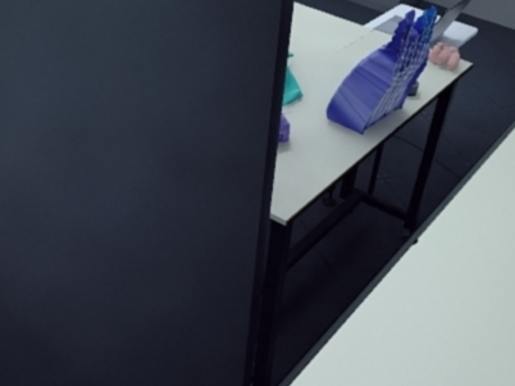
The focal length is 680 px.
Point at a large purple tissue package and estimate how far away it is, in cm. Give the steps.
Position in the image: (355, 108)
Edge pixels: (342, 125), (432, 31)
Size in the image = √((432 - 342)² + (125 - 31)²) = 130 px
Real size ≈ 35.6 cm
Distance from the camera = focal length · real size / size in the image = 680 · 35.6 / 130 = 186.2 cm
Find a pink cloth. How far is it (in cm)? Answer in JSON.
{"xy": [450, 54], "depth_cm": 234.5}
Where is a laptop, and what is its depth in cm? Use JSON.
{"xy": [454, 13], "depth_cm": 282.8}
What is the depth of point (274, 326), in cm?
193.1
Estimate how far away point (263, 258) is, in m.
1.594
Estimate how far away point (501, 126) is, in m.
3.725
